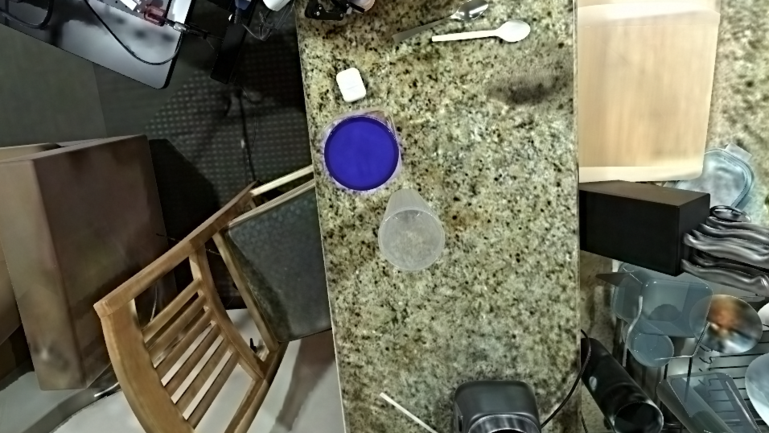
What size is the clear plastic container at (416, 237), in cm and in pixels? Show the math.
Actual span: about 10.0 cm
Edges: (382, 221), (444, 242)
Span in the image = sqrt((444 - 382)^2 + (242 - 221)^2) = 65 px
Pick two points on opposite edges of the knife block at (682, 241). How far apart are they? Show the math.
Actual span: about 15.9 cm
Edges: (675, 276), (693, 190)
Span in the image = sqrt((693 - 675)^2 + (276 - 190)^2) = 88 px
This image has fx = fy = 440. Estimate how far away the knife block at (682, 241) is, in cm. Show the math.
Distance from the camera = focal length * actual span / span in the image = 440 * 15.9 / 88 = 79.5 cm
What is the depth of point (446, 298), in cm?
89.1
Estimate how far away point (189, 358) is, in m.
1.051
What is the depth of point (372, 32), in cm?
80.4
